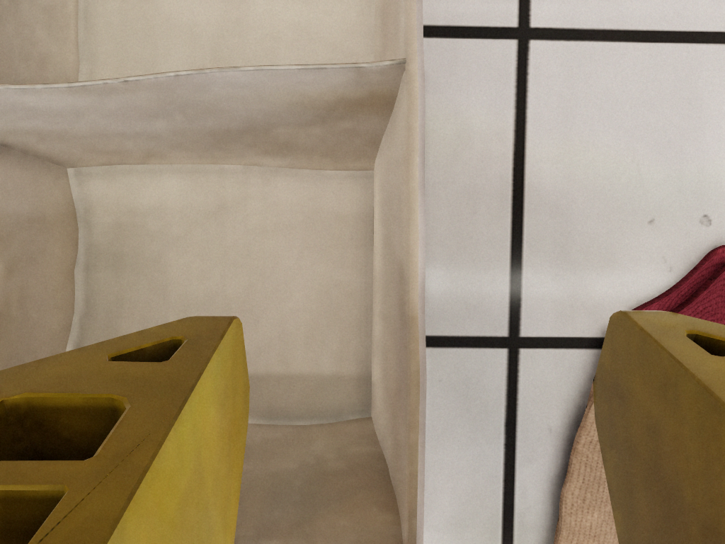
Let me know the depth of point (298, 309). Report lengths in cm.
Approximately 19.6 centimetres.

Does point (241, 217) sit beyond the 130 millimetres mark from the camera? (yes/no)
Yes.

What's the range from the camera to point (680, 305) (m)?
Approximately 0.251 metres.

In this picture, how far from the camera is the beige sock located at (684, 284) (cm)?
Approximately 25.2 centimetres.

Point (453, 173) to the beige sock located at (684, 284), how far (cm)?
Approximately 8.4 centimetres.

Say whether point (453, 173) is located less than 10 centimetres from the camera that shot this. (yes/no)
No.

